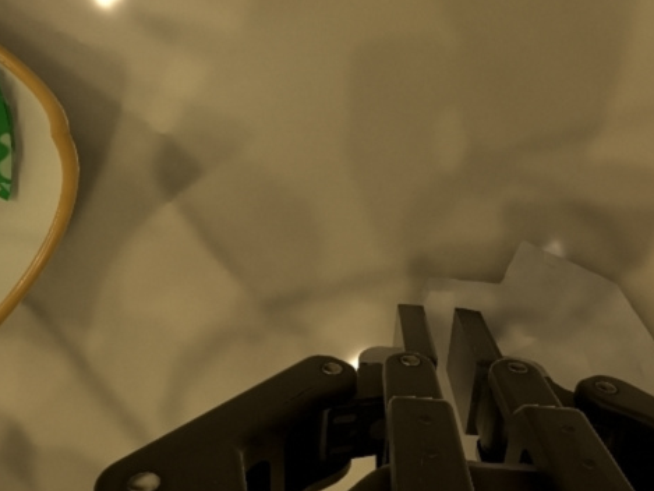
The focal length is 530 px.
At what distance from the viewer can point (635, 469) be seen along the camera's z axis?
0.11m

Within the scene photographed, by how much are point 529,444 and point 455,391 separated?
60mm

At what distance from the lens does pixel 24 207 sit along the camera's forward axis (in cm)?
16.5

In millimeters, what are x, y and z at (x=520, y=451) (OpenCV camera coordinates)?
(37, 39, 97)

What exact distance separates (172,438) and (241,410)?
1.4 centimetres

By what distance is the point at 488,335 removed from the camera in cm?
14.6

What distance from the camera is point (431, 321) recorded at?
16.7cm

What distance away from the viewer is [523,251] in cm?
16.1

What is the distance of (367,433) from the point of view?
4.64 inches

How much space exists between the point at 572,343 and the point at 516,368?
0.165 ft

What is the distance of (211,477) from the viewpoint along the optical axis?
0.08m

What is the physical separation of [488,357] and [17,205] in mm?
145

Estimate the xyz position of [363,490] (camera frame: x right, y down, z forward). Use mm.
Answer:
(6, 40, 85)

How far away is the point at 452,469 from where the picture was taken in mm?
81

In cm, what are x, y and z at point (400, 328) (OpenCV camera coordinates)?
(2.1, 2.4, 14.9)

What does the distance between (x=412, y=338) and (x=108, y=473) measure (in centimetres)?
8.2

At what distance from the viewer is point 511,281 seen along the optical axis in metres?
0.16
